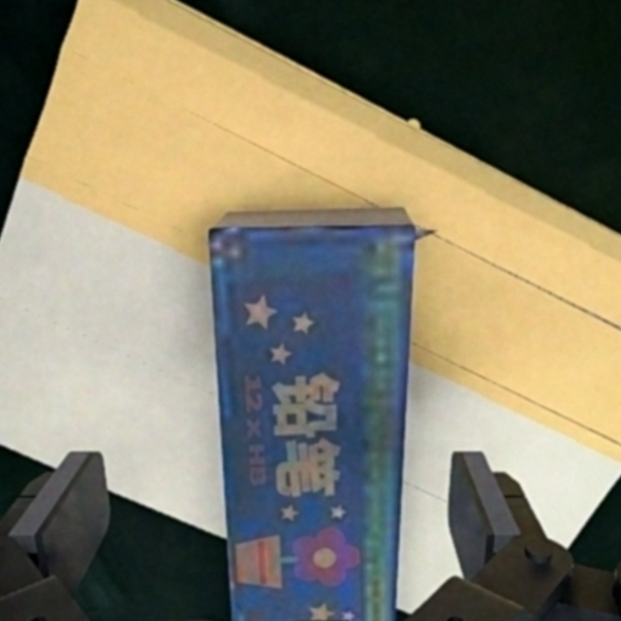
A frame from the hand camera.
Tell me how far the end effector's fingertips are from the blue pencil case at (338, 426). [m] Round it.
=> About 0.03 meters
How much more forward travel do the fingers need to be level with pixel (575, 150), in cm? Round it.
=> About 6 centimeters
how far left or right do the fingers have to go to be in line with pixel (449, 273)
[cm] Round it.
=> Right by 5 centimeters
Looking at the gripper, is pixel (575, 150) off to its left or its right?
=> Right
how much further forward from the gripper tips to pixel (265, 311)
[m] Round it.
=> About 0.02 meters
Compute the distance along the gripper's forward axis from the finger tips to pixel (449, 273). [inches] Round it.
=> About 2 inches
